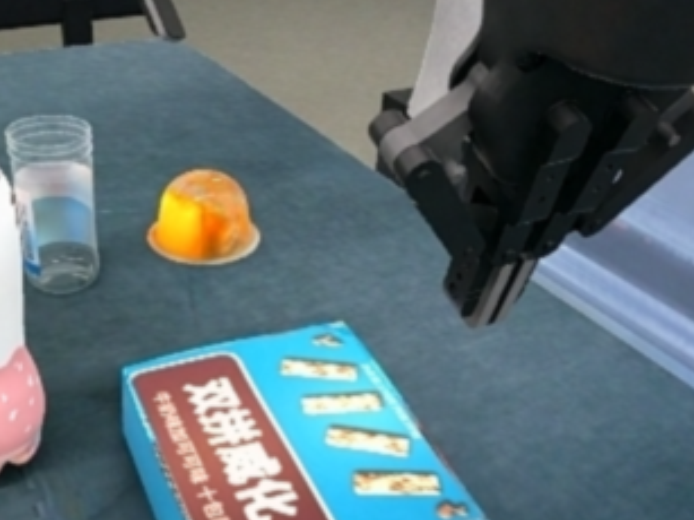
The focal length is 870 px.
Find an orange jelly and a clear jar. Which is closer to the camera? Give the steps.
Orange jelly: pixel (202, 206), depth ≈ 66.2 cm
Clear jar: pixel (48, 170), depth ≈ 56.8 cm
Comparison: 56.8 < 66.2
Closer: clear jar
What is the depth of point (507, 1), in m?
0.23
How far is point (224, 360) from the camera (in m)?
0.49
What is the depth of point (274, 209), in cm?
75.7
